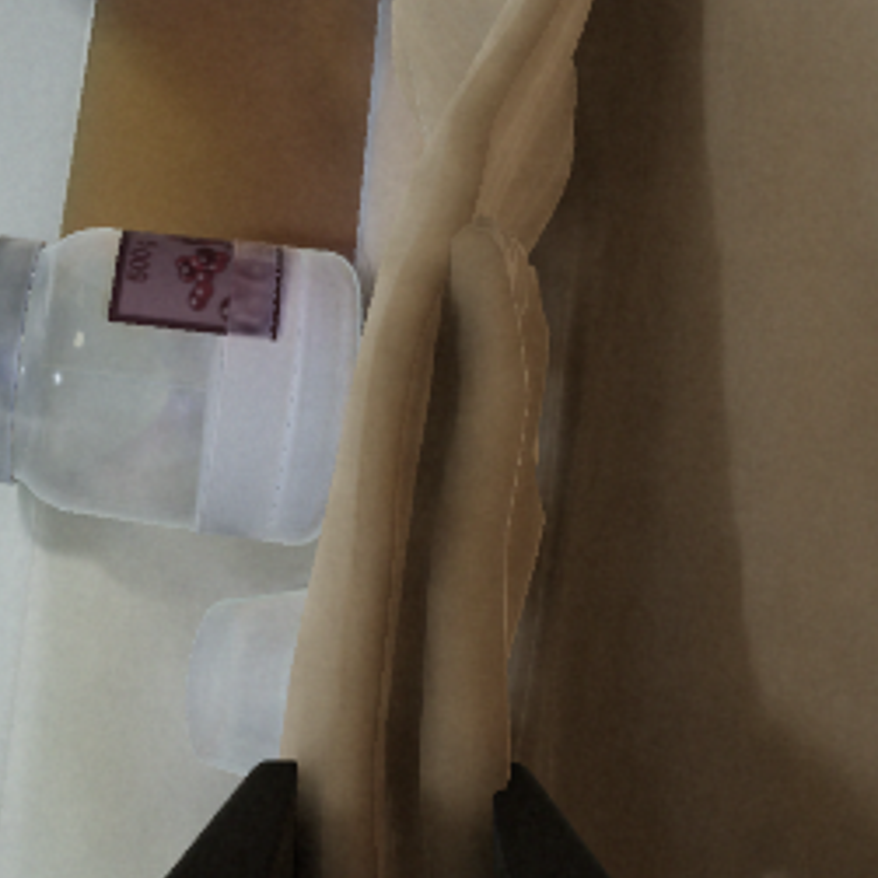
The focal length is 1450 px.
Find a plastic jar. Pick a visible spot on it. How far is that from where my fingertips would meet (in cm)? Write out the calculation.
Where the fingertips would meet: pixel (391, 821), depth ≈ 11.5 cm
Plastic jar: pixel (117, 330), depth ≈ 62.3 cm
Forward = object depth − fingertip depth = 62.3 − 11.5 = 50.8 cm
Right of the fingertips ≈ -13.5 cm
Down from the fingertips ≈ -7.2 cm
Straight-line distance = √(forward² + right² + down²) = √(50.8² + (-13.5)² + (-7.2)²) = 53.1 cm
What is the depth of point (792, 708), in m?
0.118
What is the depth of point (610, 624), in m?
0.192
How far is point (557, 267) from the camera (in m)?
0.323
